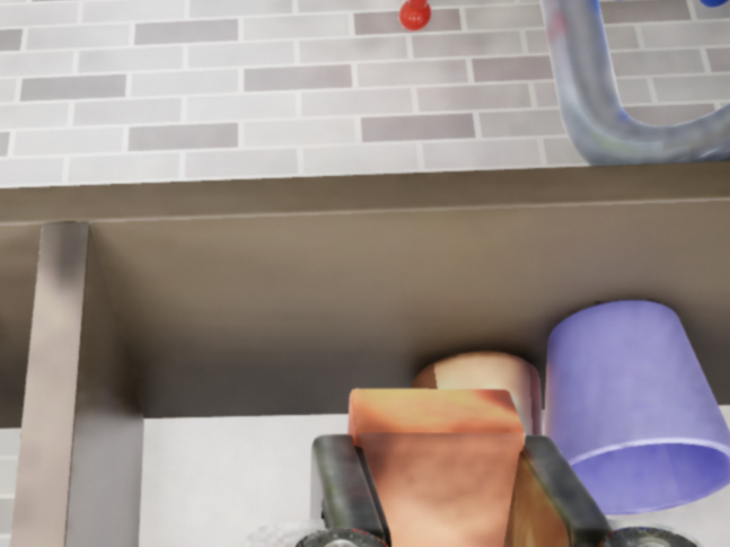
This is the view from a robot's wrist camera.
Query: Tell me how far the end effector's fingertips are from the blue-purple beaker.
Result: 12.4 cm
